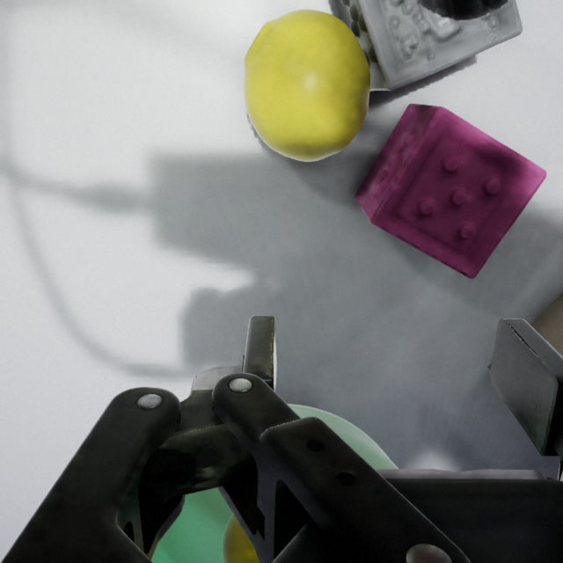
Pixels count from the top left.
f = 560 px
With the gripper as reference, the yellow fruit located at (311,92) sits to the left.
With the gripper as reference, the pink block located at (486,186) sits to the right.
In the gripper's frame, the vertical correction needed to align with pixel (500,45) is 91 millimeters up.
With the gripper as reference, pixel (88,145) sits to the left.
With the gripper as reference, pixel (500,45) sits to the right.
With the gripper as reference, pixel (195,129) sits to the left.
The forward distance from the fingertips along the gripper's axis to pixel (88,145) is 124 millimeters.
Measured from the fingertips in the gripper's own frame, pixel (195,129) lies 71 millimeters left, 53 millimeters up and 125 millimeters forward.
